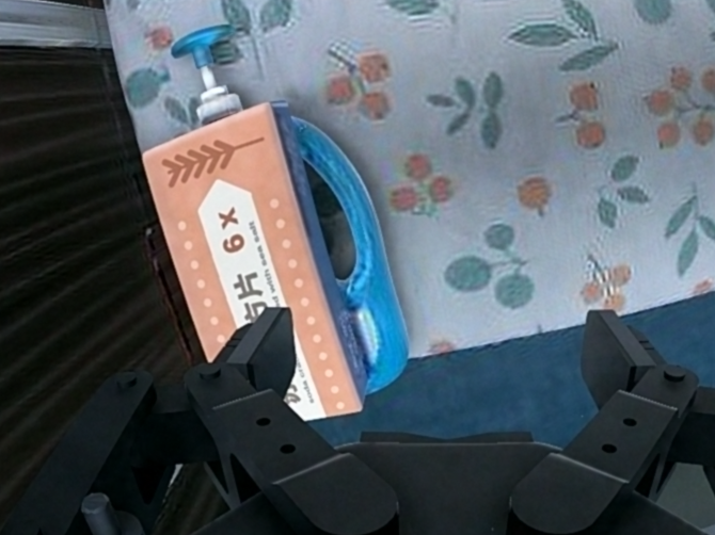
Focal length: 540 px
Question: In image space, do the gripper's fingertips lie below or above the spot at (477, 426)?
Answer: Above.

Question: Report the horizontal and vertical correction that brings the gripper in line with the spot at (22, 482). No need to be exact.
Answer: Left 0.35 meters, down 0.21 meters.

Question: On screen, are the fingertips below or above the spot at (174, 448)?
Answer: Above.

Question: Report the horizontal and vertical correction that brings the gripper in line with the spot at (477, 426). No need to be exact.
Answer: Right 0.04 meters, down 0.22 meters.

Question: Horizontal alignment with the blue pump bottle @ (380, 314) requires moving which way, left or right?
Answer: Left.

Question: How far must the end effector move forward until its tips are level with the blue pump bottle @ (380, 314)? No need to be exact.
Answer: 0.20 meters.

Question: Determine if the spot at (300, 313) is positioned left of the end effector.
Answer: Yes.

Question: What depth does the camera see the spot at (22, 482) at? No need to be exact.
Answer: 0.34 meters.

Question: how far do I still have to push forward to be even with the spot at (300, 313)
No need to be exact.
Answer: 0.16 meters.

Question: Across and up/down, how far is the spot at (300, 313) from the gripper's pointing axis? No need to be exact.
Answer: Left 0.08 meters, down 0.06 meters.

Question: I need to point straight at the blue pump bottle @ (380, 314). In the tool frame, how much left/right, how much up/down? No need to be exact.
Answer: Left 0.04 meters, down 0.08 meters.

